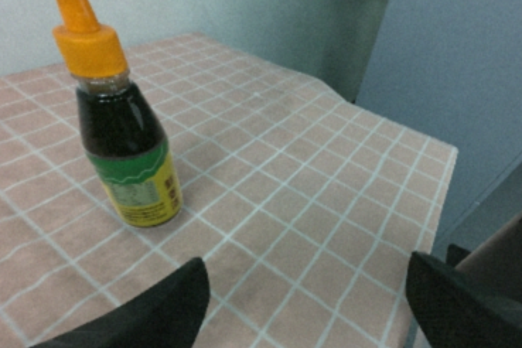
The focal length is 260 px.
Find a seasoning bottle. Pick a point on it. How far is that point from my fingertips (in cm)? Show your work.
Where the fingertips would meet: at (306, 275), depth ≈ 11.5 cm
Seasoning bottle: at (126, 170), depth ≈ 18.6 cm
Forward = object depth − fingertip depth = 18.6 − 11.5 = 7.1 cm
Right of the fingertips ≈ -12.3 cm
Down from the fingertips ≈ -5.3 cm
Distance = √(forward² + right² + down²) = √(7.1² + (-12.3)² + (-5.3)²) = 15.2 cm
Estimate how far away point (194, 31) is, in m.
0.599
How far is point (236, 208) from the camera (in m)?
0.274
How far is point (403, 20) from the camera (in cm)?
63.6
